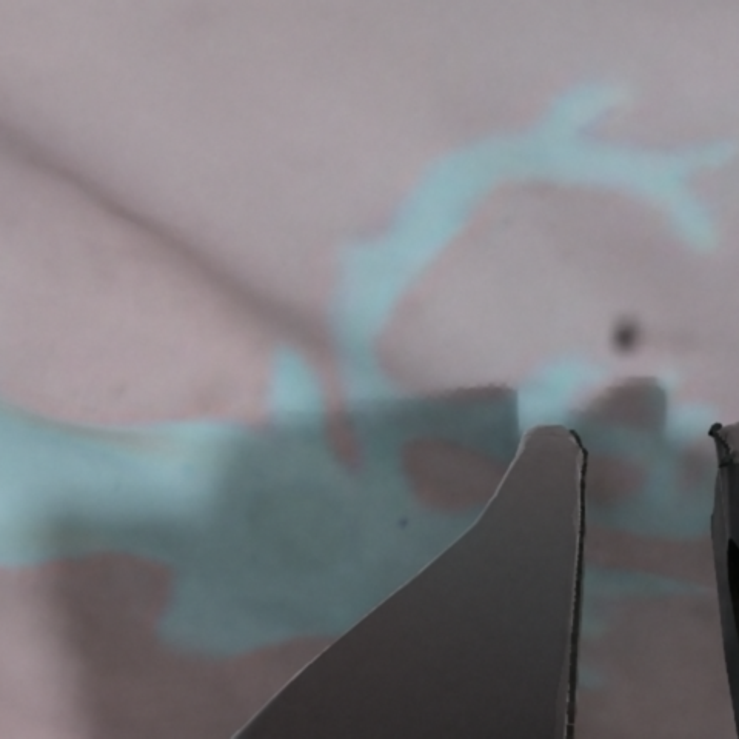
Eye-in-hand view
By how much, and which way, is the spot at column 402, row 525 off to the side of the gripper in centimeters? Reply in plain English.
Something like 3 cm to the left.

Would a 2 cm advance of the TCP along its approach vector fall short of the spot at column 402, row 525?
yes

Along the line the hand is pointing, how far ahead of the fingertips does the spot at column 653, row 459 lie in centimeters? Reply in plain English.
Estimated 3 cm.

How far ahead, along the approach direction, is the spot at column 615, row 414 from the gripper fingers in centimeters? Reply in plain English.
3 cm ahead.

